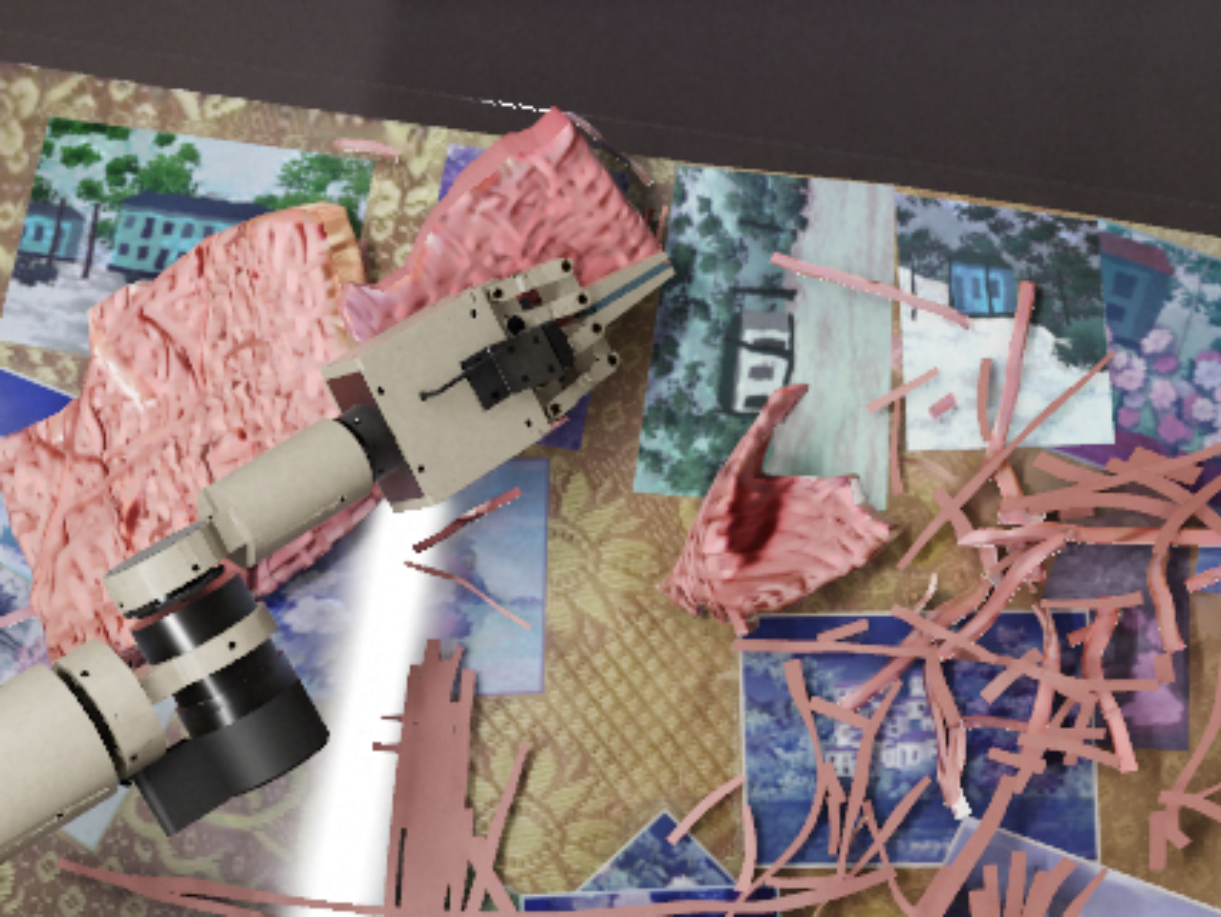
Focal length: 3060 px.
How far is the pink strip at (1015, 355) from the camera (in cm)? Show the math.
Physical size ≈ 9.6 cm
Endpoints: (994, 458), (1031, 284)
Size in the image = √((1031 − 994)² + (458 − 284)²) = 178 px
Distance from the camera = focal length × physical size ÷ size in the image = 3060 × 9.6 ÷ 178 = 165.0 cm
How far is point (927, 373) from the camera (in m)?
1.601
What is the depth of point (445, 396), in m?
1.492
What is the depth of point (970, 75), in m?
2.463
